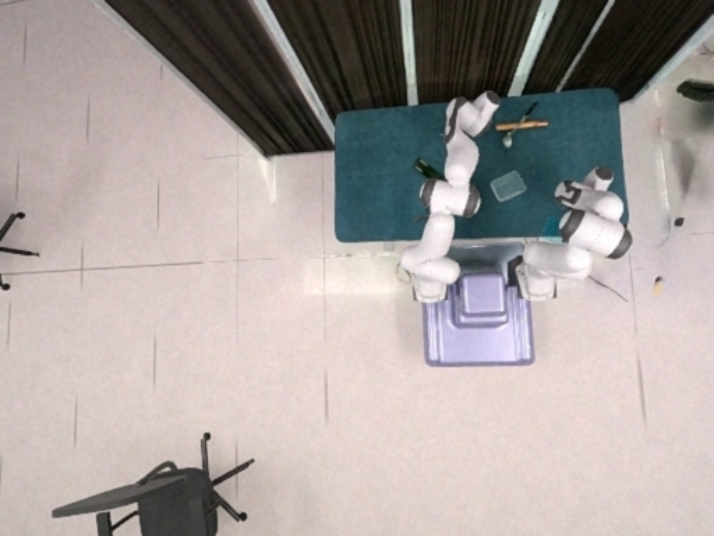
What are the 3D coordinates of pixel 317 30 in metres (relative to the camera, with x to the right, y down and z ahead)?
(-0.175, -1.049, 1.850)

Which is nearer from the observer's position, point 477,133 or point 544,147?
point 477,133

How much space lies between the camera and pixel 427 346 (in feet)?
7.924

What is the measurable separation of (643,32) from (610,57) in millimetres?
161

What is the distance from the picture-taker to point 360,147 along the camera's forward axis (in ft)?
7.328

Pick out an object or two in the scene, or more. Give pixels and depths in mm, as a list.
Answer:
- clear plastic container [505,183]: 2082 mm

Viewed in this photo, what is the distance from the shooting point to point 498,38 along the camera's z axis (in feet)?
7.144

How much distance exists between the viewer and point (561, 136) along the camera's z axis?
2058mm

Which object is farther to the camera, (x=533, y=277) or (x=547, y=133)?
(x=547, y=133)

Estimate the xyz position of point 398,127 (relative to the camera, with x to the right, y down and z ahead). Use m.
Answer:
(0.217, -0.738, 2.207)

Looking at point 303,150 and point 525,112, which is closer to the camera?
point 525,112

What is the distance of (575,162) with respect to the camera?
6.676 ft

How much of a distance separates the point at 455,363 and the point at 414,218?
2.877 feet

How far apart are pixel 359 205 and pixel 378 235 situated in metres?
0.189

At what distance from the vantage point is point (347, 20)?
1877mm

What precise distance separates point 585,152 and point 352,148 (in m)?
1.153

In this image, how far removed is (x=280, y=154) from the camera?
3.052 meters

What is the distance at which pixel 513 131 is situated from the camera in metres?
2.100
